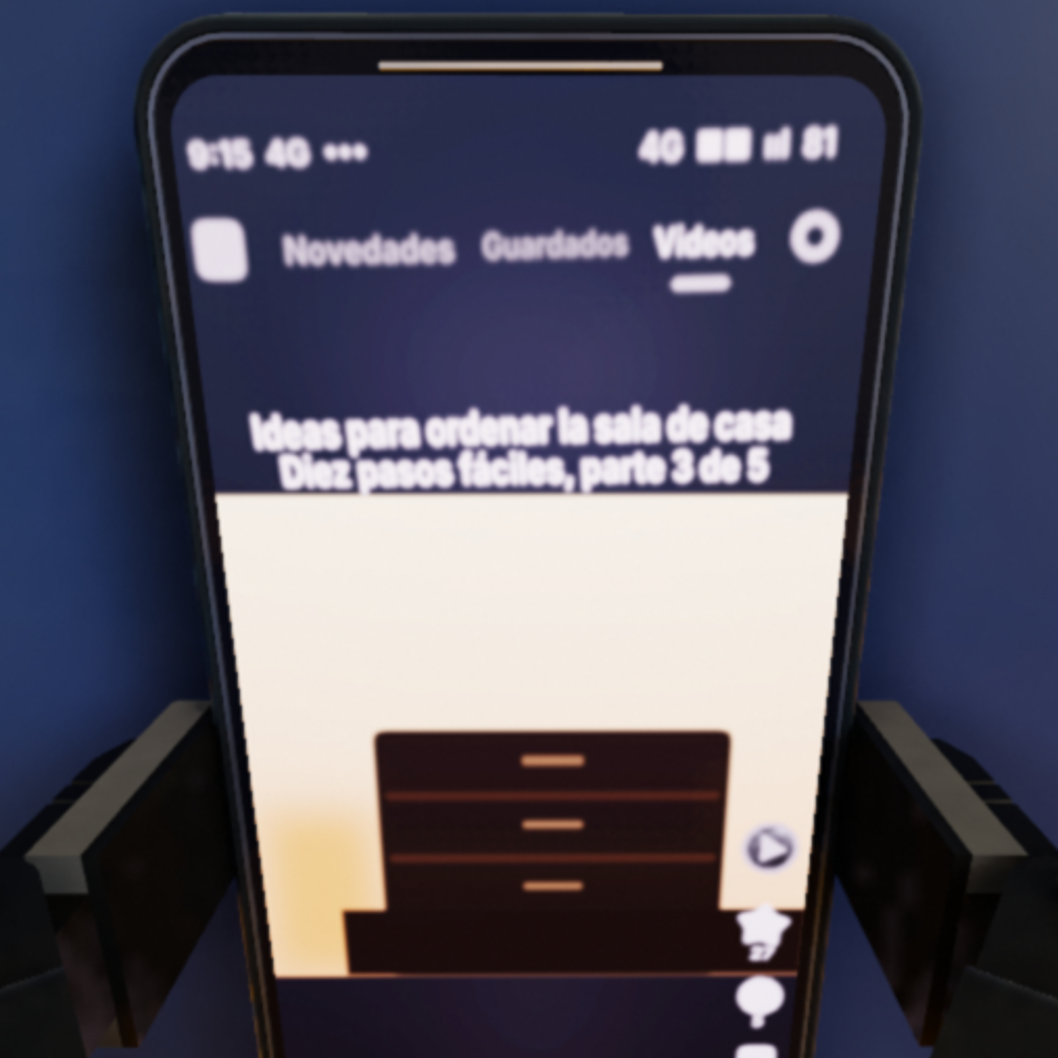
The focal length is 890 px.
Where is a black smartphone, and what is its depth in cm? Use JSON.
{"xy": [554, 892], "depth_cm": 11.2}
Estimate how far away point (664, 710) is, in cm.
10.4
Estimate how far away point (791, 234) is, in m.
0.088
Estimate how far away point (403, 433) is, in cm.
9.4
